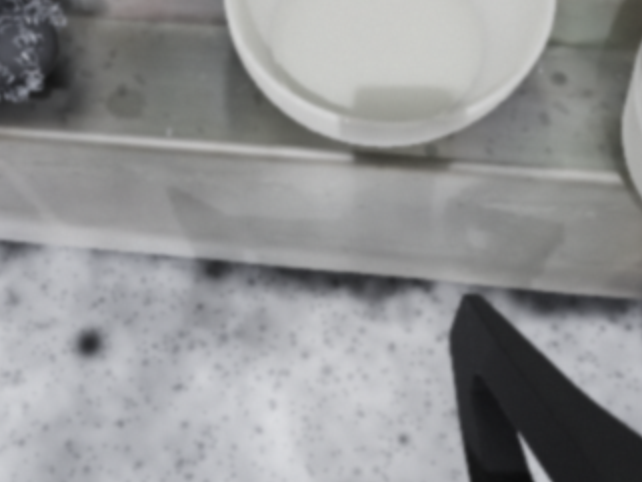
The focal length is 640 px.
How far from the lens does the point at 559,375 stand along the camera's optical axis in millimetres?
102

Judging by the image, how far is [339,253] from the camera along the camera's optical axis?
0.29 m

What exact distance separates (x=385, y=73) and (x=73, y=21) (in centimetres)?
11.7

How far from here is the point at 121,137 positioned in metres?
0.21

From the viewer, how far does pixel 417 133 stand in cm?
17.6

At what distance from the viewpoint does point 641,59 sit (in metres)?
0.19

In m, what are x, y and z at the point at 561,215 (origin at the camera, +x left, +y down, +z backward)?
(-0.084, -0.009, -0.241)

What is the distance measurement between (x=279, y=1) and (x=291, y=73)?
1.10 inches

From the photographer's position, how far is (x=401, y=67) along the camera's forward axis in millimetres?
207

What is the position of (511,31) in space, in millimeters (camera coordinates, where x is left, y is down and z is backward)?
(-57, -64, -205)

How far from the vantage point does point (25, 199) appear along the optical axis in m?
0.26

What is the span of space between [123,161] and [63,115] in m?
0.03

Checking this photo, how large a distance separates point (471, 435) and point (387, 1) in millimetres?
147

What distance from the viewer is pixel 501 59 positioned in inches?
8.07

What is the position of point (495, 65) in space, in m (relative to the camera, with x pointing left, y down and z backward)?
(-0.052, -0.054, -0.206)

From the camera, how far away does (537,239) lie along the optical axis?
0.864 ft
